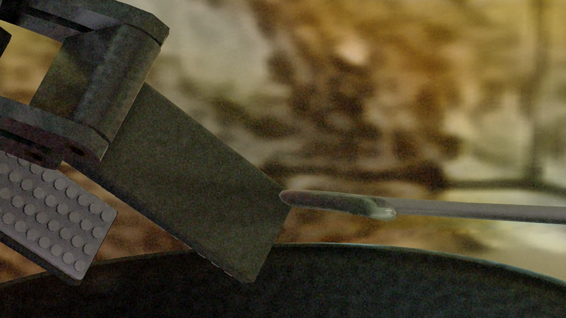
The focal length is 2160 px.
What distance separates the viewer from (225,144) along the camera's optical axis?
49.3 centimetres

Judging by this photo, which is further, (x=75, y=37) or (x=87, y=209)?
(x=87, y=209)

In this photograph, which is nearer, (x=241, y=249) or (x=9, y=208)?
(x=241, y=249)

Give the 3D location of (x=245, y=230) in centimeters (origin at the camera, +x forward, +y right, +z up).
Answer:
(49.6, -0.9, -1.6)

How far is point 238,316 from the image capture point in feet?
2.25

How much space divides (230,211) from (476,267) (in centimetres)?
18.6

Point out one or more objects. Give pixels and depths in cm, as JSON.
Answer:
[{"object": "long thin rod", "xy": [441, 208], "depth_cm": 51.1}]

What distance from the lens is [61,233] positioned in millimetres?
569

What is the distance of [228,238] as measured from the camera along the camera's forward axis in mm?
493

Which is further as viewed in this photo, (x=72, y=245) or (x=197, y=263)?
(x=197, y=263)

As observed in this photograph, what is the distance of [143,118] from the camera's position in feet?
1.58

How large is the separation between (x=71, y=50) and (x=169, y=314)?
22.6 centimetres

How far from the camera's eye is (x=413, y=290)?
26.62 inches

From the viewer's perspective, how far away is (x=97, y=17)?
46.1cm

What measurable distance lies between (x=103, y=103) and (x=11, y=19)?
0.05 meters

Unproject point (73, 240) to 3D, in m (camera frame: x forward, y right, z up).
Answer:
(0.570, -0.055, -0.022)

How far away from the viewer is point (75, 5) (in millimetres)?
461

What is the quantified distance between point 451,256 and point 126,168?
21.1 centimetres
